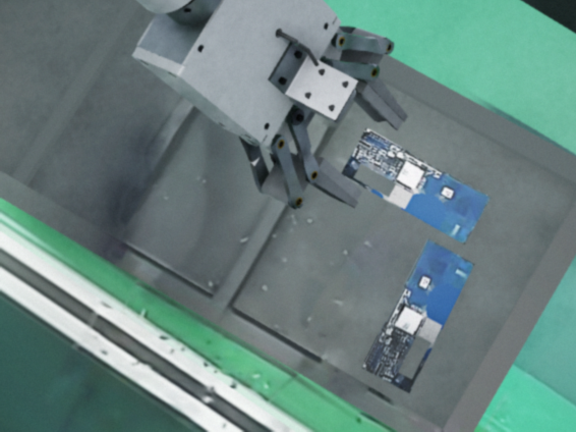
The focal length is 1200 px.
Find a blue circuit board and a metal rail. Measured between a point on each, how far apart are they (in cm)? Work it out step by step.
Blue circuit board: pixel (436, 270), depth ≈ 81.1 cm
Metal rail: pixel (30, 272), depth ≈ 83.2 cm
Offset across the image ≈ 28.0 cm
Depth offset = 83.2 − 81.1 = 2.1 cm
Straight-line distance = √(offset across the image² + depth offset²) = √(28.0² + 2.1²) = 28.1 cm
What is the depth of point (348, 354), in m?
0.811
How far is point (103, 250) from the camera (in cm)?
81.9
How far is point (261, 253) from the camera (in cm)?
82.4
